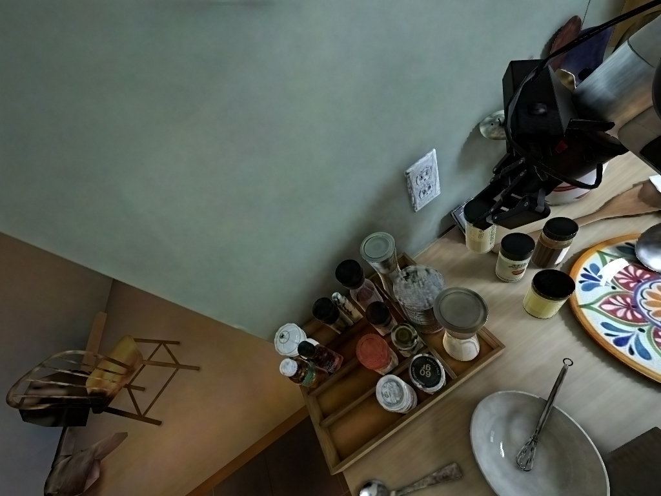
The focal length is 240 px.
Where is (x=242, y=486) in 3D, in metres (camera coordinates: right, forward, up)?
(-0.485, 1.313, -1.313)

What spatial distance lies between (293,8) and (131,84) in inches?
6.66

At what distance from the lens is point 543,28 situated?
379 millimetres

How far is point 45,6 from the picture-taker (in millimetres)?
174

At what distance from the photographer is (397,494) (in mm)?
387

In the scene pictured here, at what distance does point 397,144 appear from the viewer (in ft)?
1.27

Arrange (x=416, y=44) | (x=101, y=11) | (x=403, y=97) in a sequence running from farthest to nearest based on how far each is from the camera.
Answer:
(x=403, y=97) > (x=416, y=44) > (x=101, y=11)

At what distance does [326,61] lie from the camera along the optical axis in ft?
0.90

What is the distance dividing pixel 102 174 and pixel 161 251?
0.11m

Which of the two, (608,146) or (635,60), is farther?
(608,146)

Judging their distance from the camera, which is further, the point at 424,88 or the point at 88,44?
the point at 424,88

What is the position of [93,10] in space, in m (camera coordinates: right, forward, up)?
(-0.182, 0.184, 0.183)

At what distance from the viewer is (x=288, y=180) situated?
340mm

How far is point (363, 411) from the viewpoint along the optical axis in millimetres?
465

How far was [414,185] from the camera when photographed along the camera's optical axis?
45.6 cm

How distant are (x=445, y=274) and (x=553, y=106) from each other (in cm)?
39.1

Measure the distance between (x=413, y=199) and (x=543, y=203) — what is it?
8.56 inches
